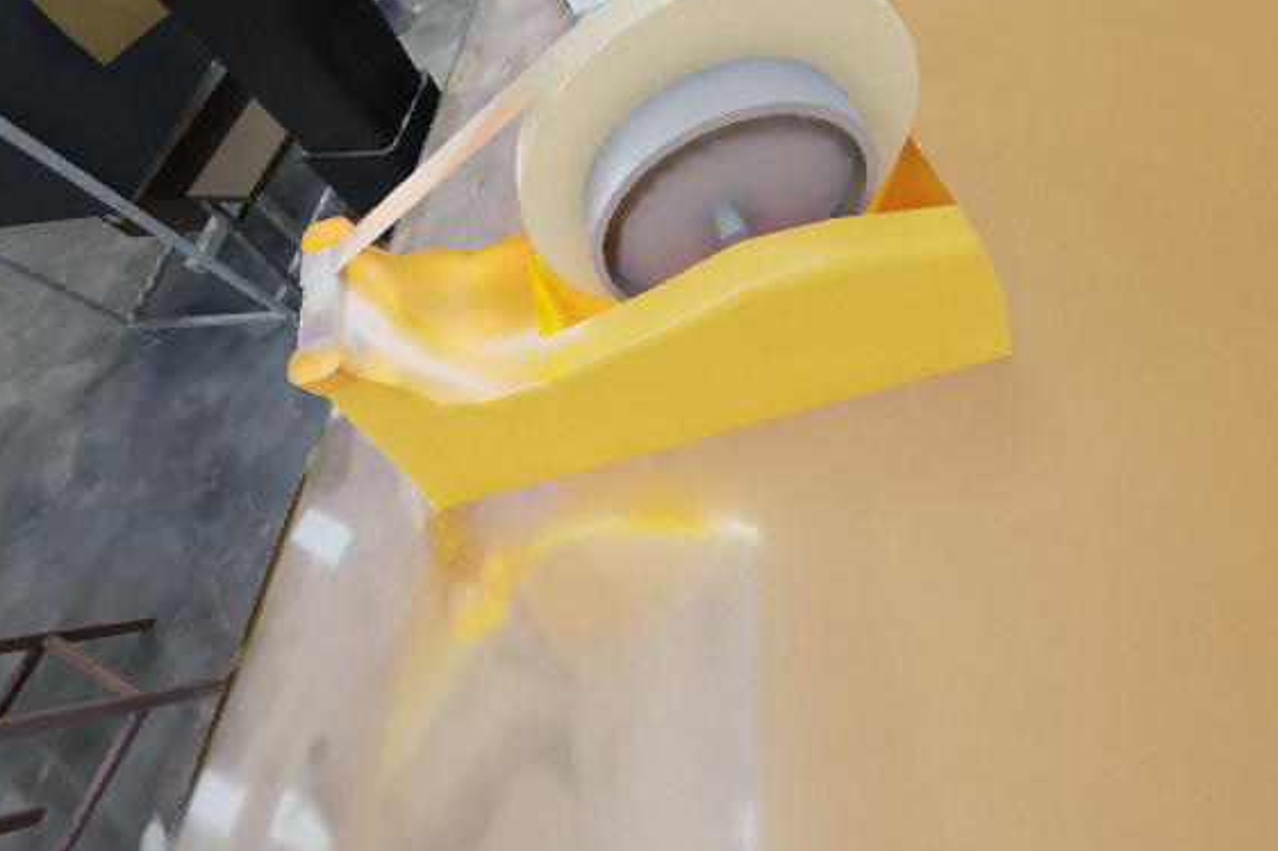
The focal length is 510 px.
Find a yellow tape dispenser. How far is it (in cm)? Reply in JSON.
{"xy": [906, 299], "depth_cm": 14.3}
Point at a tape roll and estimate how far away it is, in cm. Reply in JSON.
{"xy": [742, 146], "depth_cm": 12.1}
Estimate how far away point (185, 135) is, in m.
1.332
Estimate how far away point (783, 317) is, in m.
0.139
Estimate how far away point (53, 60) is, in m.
1.030
